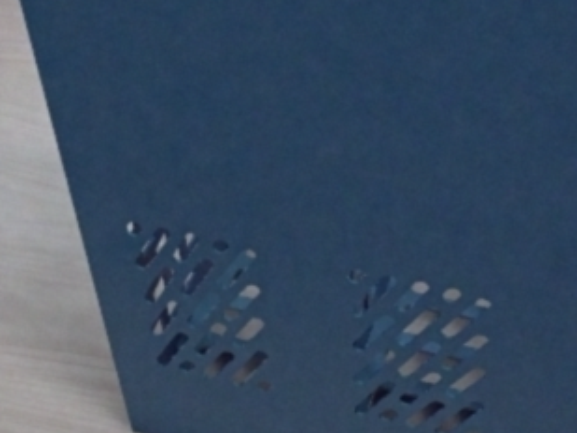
<question>The point at (402, 193) — depth?
a: 0.393 m b: 0.758 m</question>
<answer>a</answer>
<question>Compute the depth of the point at (303, 55) in camera coordinates.
a: 1.702 m b: 0.788 m c: 0.169 m d: 0.365 m</question>
<answer>d</answer>
<question>Give me the depth of the point at (282, 357).
a: 2.168 m b: 0.478 m c: 4.619 m d: 1.018 m</question>
<answer>b</answer>
<question>Measure the point at (520, 6) to the point at (282, 357), straight line.
a: 0.433 m b: 0.194 m c: 0.130 m d: 0.290 m</question>
<answer>b</answer>
<question>What's the distance to the point at (411, 295) from the camera position?
a: 0.315 m b: 0.590 m</question>
<answer>b</answer>
